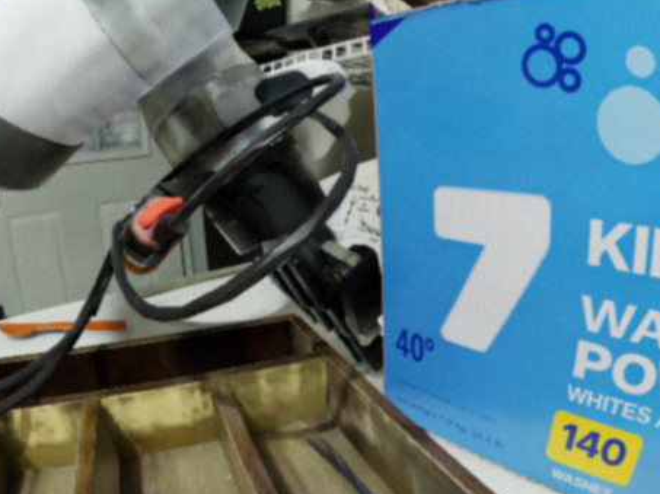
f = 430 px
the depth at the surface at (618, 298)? From the viewpoint of this photo, the surface at (618, 298) is 14.7 cm away.
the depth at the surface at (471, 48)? The surface at (471, 48) lies at roughly 17.7 cm from the camera.
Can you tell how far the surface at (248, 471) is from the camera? The surface at (248, 471) appears at a camera distance of 14.8 cm.
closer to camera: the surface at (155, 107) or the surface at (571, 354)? Between the surface at (155, 107) and the surface at (571, 354), the one closer to the camera is the surface at (571, 354).
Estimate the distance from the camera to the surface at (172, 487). The surface at (172, 487) appears at a camera distance of 18.6 cm.
